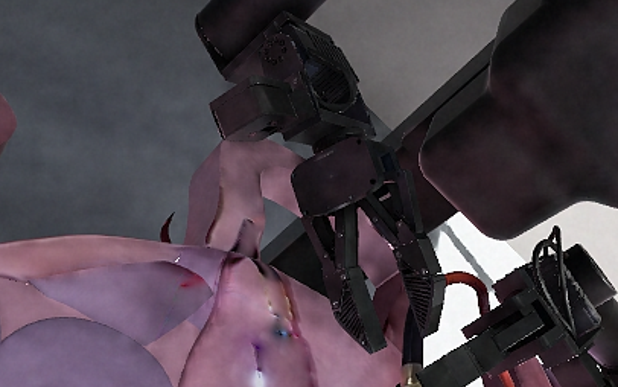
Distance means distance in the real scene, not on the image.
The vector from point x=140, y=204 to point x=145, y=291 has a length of 60.8 in.
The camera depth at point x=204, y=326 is 18.8 in.
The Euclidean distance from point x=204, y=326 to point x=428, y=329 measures 7.8 in.
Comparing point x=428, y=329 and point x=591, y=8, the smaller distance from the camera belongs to point x=428, y=329.
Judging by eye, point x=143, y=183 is 78.7 in from the camera.
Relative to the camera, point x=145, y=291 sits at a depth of 17.8 in.
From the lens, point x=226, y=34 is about 20.2 in away.
